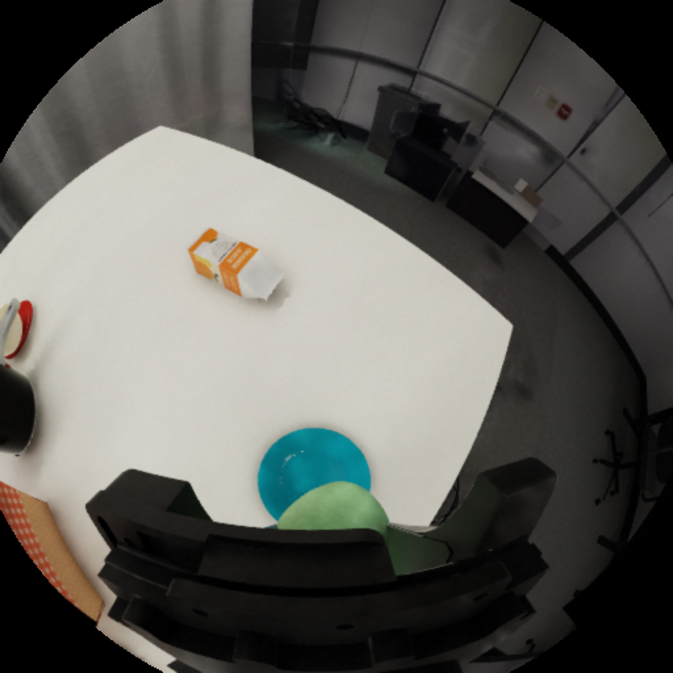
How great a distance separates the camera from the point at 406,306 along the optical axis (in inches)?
11.77

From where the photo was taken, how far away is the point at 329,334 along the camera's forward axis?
26.7 centimetres

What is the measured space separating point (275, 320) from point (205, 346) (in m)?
0.077

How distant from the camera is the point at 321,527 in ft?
0.327

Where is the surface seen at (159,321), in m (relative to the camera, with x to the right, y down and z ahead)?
(-0.191, -0.016, 0.236)

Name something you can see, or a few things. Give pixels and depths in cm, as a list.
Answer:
- toy juice carton [243, 263]: 23.5 cm

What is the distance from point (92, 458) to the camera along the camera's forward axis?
0.163 metres

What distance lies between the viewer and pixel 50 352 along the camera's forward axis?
0.186 meters

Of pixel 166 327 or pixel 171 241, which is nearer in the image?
pixel 166 327

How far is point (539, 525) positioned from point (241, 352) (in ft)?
5.909

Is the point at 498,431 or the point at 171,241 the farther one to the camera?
the point at 498,431

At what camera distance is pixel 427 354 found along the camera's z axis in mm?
280

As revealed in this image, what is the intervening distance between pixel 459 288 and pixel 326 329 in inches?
7.86

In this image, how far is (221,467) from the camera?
0.647 ft

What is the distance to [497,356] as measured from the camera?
0.980ft

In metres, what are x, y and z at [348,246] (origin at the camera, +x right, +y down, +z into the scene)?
(0.016, -0.115, 0.320)

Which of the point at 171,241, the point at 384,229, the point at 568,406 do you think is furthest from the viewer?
the point at 568,406

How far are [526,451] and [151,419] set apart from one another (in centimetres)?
160.1
